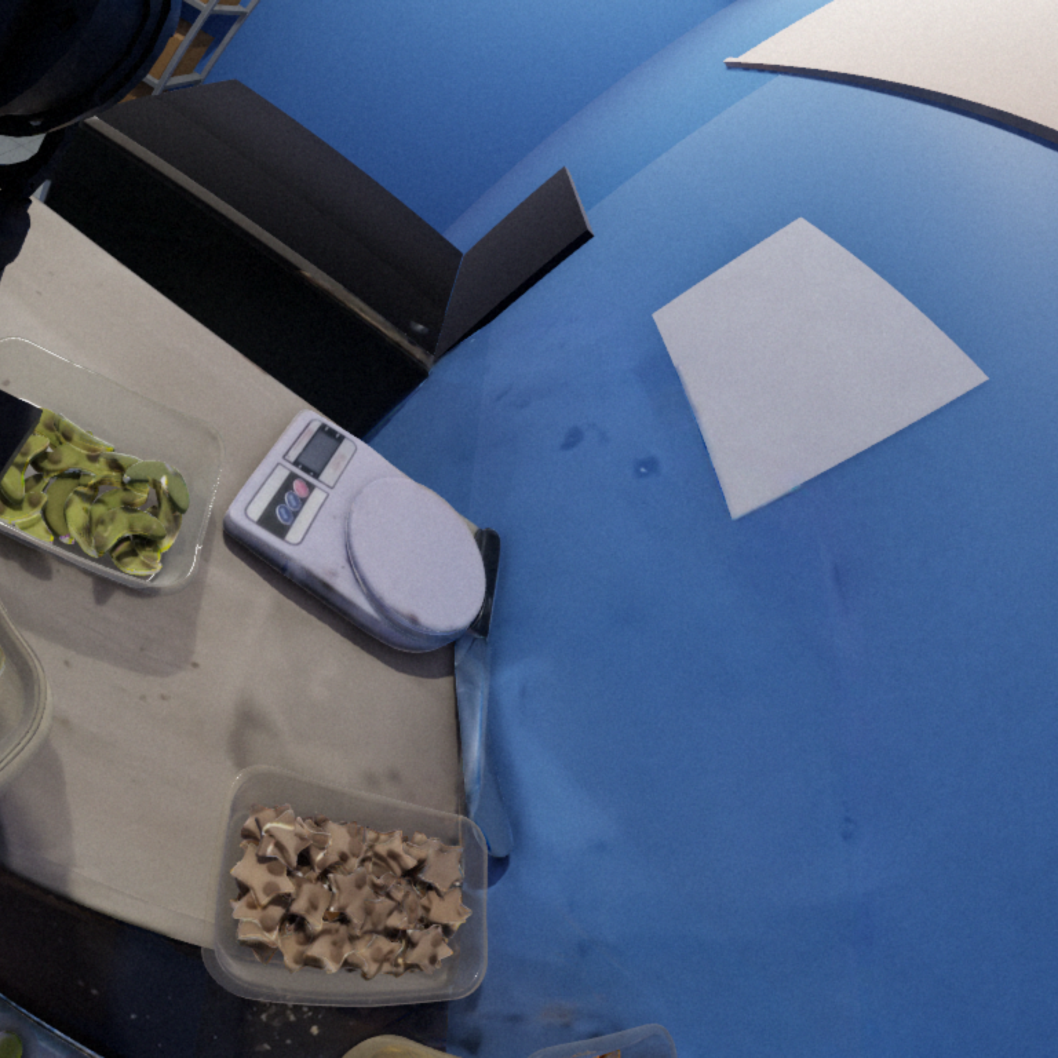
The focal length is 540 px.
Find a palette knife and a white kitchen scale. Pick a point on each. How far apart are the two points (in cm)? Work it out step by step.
Palette knife: at (485, 807), depth: about 36.6 cm
White kitchen scale: at (349, 554), depth: about 40.4 cm
Gap across the image: about 21.4 cm
Depth gap = 40.4 - 36.6 = 3.8 cm
Total distance = sqrt(gap across the image^2 + depth gap^2) = sqrt(21.4^2 + 3.8^2) = 21.7 cm
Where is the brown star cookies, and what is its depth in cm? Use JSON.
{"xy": [334, 947], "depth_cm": 24.1}
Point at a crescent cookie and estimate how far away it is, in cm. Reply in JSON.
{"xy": [152, 467], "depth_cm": 30.6}
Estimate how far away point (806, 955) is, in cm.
18.0
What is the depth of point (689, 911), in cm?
23.9
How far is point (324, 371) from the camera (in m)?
1.038
